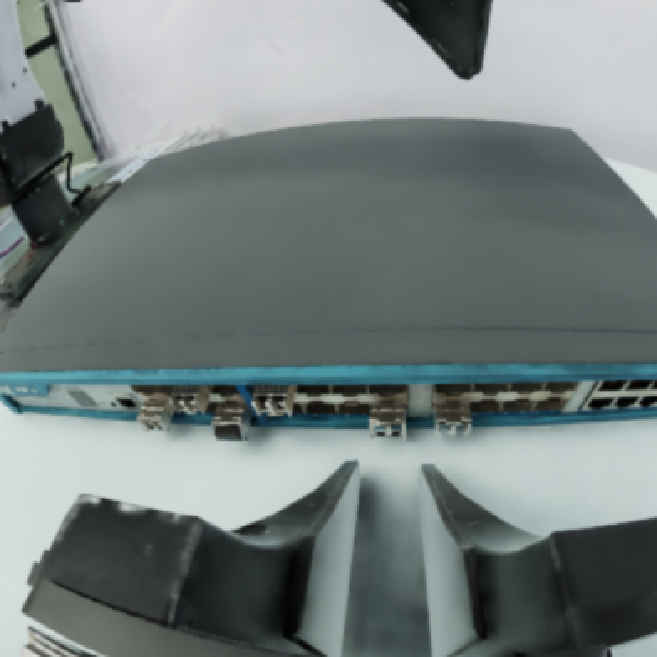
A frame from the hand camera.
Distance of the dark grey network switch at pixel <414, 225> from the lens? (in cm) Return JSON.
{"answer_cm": 18.5}

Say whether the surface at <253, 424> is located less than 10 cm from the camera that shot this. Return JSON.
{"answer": false}

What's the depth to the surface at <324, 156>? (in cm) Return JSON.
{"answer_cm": 26.8}

